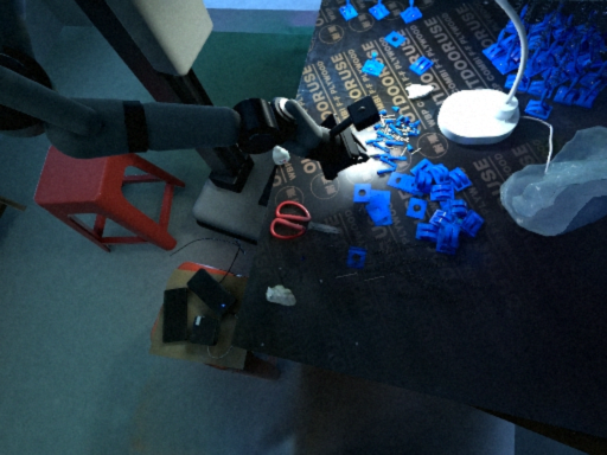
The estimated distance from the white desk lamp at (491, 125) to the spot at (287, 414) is 1.22 m.
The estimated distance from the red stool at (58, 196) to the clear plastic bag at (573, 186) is 1.52 m.
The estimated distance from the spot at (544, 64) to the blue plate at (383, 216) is 0.50 m.
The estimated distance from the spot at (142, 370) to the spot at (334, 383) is 0.83 m.
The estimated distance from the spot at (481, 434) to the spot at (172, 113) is 1.43 m.
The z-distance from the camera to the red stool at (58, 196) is 1.27 m.
